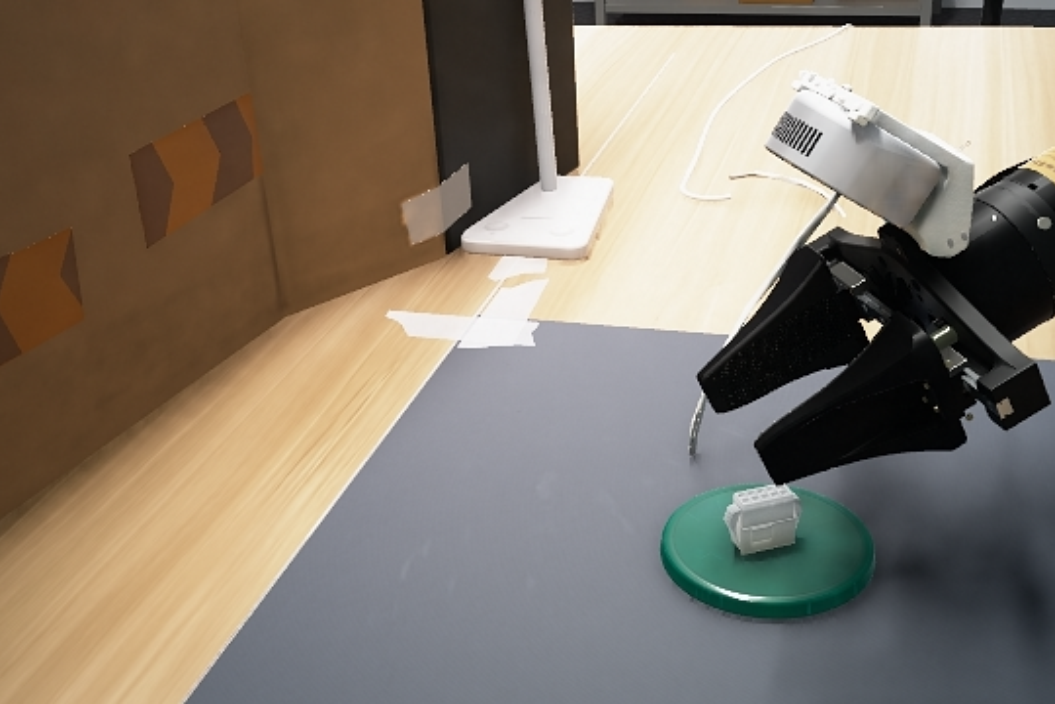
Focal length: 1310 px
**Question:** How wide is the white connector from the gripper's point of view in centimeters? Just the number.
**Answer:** 3.3

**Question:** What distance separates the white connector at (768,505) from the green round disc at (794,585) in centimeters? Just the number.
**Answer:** 3.4

